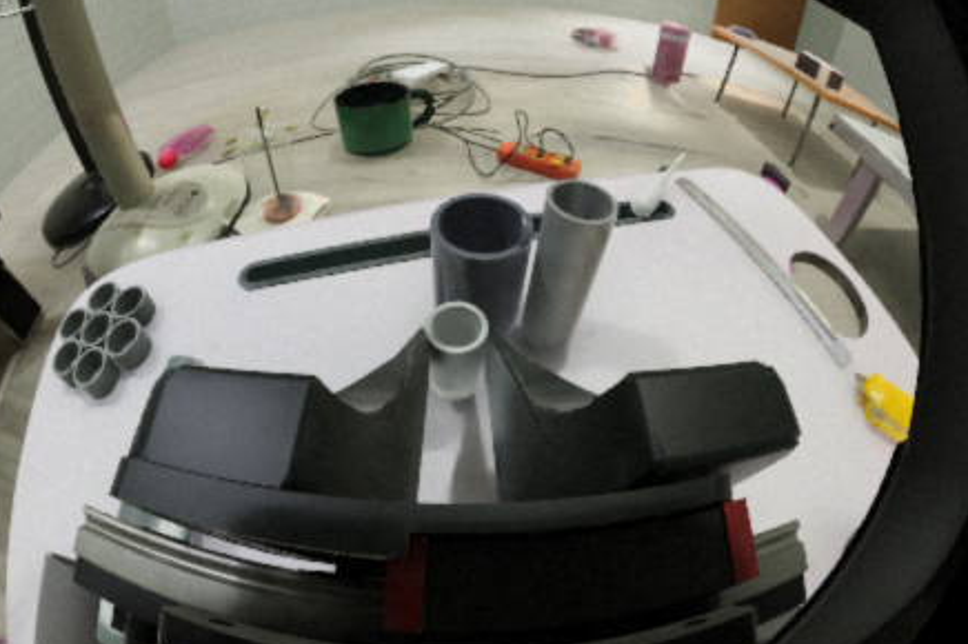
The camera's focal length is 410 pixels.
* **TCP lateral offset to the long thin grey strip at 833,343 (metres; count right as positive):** +0.242
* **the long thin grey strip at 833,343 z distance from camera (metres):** 0.170
